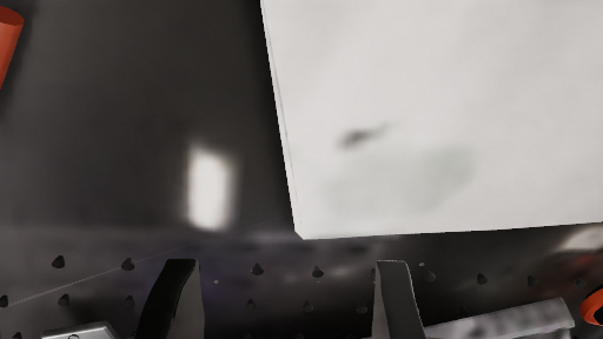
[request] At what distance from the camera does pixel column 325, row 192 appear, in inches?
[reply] About 9.1 in.
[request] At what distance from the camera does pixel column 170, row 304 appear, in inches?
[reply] About 4.8 in.
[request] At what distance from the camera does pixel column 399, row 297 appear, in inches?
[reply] About 5.0 in.
